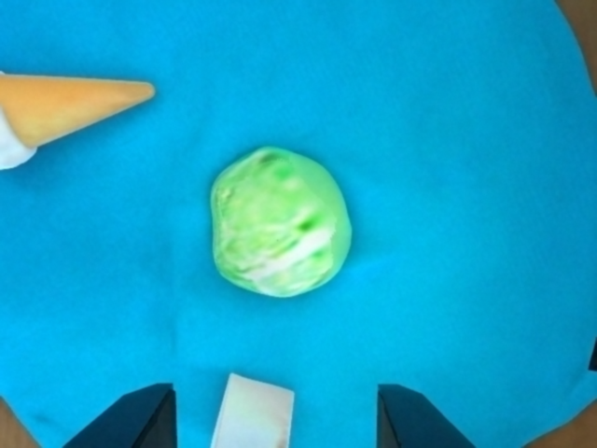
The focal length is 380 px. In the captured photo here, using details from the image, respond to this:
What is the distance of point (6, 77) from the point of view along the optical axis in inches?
5.41

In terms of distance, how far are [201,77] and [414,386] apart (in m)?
0.164

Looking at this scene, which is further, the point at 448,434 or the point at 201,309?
the point at 201,309

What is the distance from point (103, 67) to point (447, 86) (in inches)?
5.65

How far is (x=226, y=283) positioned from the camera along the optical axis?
16.1 cm

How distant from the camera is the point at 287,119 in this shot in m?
0.161

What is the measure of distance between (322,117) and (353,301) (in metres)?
0.081

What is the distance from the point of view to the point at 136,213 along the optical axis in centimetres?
16.5

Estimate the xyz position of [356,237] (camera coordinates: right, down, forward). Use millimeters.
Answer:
(26, 6, 168)

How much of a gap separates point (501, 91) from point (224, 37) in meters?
0.118

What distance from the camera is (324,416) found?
0.580ft

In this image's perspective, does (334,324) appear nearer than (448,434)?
No

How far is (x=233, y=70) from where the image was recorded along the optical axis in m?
0.156

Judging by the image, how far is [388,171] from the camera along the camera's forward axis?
16.6 centimetres

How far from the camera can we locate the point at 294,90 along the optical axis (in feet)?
0.524

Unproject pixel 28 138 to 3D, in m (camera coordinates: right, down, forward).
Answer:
(-0.100, -0.032, 0.142)
